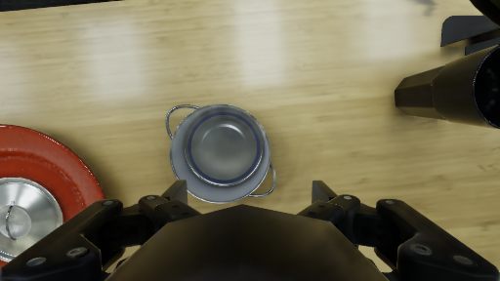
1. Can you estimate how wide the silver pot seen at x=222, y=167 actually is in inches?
4.7 inches
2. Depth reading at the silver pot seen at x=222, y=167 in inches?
13.4 inches
